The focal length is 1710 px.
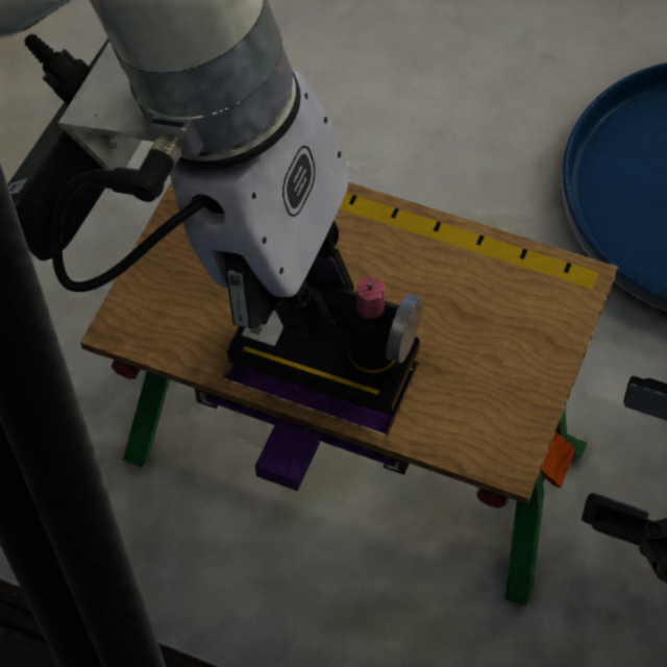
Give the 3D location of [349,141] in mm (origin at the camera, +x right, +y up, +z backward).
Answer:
(13, 160, -1426)

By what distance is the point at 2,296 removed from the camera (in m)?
0.41

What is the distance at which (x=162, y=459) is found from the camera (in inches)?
50.09

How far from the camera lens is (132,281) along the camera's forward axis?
111.0 centimetres

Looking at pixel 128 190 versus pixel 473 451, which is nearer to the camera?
pixel 128 190

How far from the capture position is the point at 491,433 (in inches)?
41.19

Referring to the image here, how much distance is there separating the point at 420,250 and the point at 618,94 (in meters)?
0.38

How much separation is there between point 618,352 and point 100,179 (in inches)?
23.25

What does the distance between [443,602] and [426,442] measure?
0.676ft

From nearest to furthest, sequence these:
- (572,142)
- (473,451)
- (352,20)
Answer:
(473,451)
(572,142)
(352,20)

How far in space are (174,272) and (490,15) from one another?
0.51m

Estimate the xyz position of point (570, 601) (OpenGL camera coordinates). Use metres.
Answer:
(0.167, -0.189, -1.205)

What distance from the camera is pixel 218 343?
1084mm

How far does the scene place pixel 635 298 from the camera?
133.8cm

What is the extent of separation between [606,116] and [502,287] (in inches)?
14.56

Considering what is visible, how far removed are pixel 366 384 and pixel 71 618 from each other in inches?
17.38

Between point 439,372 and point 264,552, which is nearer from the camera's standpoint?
point 439,372

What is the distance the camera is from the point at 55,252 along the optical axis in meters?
0.88

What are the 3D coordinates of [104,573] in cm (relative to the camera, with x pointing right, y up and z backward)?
(-7.4, -7.8, -55.3)

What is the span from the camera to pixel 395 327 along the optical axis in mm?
971

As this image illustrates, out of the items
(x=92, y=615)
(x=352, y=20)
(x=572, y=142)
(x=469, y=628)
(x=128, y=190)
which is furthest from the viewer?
(x=352, y=20)

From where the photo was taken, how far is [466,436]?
1.04m

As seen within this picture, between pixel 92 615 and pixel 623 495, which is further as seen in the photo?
pixel 623 495
